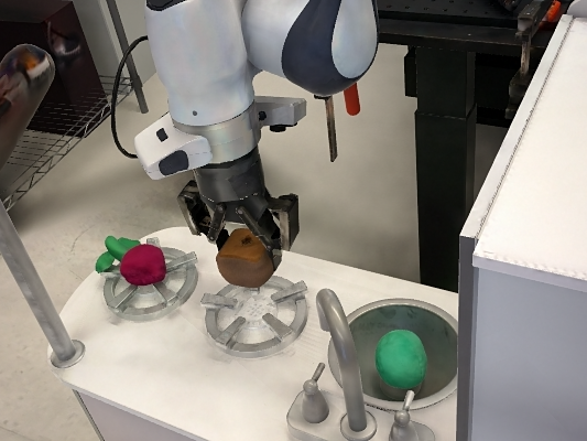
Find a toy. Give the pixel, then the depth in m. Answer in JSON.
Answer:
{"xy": [149, 271], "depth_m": 0.914}

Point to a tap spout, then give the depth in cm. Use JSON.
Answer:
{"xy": [348, 361], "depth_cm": 65.6}

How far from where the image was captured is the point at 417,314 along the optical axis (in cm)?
87.4

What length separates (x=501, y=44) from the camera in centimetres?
82.9

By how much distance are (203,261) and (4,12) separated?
4.666 feet

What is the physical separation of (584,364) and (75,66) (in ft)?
6.277

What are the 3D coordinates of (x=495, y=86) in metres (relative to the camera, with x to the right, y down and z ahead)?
(0.424, -0.282, 1.481)

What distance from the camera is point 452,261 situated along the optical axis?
1202 millimetres

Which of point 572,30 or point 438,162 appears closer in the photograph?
point 572,30

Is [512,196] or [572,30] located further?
[572,30]

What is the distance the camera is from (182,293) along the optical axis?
92.8cm

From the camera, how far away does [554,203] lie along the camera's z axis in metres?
0.417

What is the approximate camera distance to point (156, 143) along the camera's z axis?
2.288 feet

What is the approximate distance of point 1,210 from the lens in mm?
721

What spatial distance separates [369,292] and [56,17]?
148.2 cm

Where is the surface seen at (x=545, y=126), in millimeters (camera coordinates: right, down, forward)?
(170, -64, 476)

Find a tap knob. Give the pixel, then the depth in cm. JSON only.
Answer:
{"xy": [398, 430], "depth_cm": 68.9}

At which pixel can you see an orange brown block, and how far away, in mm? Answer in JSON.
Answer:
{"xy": [237, 253], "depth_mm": 811}

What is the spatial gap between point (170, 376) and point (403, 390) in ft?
0.931

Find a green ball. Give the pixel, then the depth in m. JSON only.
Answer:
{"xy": [392, 348], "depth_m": 0.829}

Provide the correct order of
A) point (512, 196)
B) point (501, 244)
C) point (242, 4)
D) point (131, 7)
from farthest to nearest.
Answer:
point (131, 7) → point (242, 4) → point (512, 196) → point (501, 244)

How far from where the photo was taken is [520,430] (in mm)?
516
